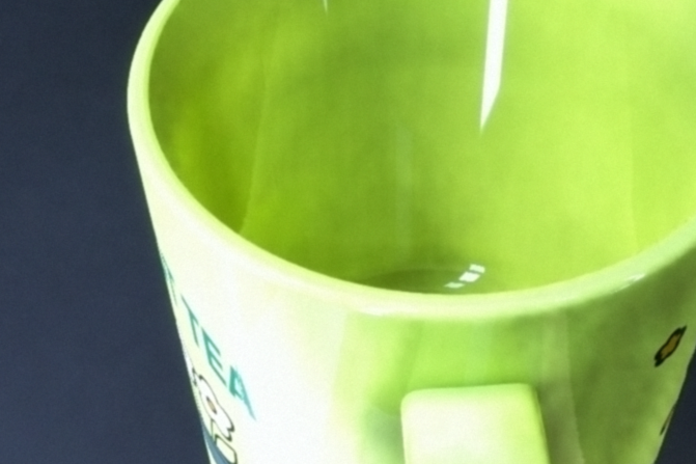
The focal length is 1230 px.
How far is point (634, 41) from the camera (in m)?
0.19
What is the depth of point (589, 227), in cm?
22.5
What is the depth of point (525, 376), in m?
0.15
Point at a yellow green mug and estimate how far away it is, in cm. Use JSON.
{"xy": [377, 124], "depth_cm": 22.2}
